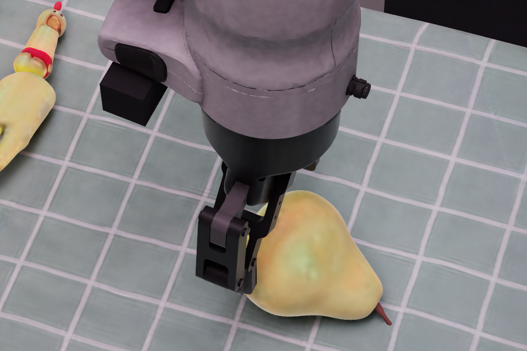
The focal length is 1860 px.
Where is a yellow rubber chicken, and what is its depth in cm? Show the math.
Location: (25, 106)
Opposite edges: (1, 79), (50, 110)
Size in pixels = sqrt((50 - 1)**2 + (110 - 79)**2) = 58 px
Actual size ~ 3.8 cm
Distance = focal length * actual size / size in pixels = 1860 * 3.8 / 58 = 121.9 cm
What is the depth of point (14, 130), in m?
1.173
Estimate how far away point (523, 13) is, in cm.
136.5
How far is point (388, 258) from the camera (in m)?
1.150
